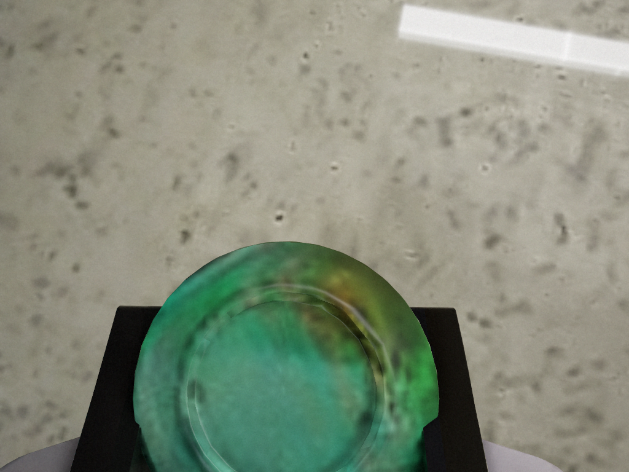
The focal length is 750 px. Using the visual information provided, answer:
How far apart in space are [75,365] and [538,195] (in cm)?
14.9

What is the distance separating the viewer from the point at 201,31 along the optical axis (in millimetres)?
241

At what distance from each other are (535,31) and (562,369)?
0.105 meters

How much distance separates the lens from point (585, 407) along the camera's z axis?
21.8 cm

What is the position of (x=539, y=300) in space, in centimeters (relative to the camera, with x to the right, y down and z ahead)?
(6.7, 1.9, 22.3)

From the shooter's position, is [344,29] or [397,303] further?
[344,29]

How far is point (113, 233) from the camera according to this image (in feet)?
0.758

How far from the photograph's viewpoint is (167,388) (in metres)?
0.094

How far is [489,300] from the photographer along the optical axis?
0.224m

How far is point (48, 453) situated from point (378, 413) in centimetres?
4.3

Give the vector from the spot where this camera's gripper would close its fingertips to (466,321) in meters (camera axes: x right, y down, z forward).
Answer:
(0.049, 0.007, 0.100)

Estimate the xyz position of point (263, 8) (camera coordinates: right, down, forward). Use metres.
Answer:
(-0.016, -0.073, 0.242)

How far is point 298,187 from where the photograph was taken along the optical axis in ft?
0.759

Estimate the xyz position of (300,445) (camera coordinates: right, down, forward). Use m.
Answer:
(-0.002, 0.026, 0.094)

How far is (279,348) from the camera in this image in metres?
0.096

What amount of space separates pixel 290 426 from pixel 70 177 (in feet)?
0.538

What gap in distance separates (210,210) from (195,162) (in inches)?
0.63

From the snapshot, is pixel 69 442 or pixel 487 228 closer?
pixel 69 442

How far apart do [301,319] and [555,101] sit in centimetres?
16.5

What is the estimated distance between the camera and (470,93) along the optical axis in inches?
9.23

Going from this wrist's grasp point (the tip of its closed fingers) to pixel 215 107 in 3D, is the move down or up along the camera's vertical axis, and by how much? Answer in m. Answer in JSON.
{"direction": "up", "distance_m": 0.059}

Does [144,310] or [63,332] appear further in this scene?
[63,332]

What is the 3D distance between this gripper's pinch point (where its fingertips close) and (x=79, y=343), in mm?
123

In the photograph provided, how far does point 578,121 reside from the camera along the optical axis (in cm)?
23.2

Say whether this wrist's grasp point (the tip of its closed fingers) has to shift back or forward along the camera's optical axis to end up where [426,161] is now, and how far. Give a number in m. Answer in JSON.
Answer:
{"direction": "forward", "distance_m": 0.108}
